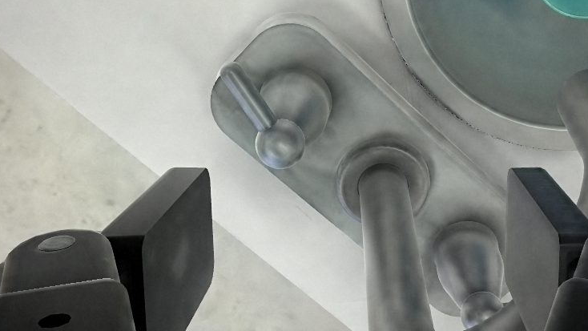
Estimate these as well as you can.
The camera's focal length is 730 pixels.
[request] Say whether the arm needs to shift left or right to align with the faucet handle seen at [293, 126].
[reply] left
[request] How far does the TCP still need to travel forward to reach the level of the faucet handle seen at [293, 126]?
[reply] approximately 10.9 cm
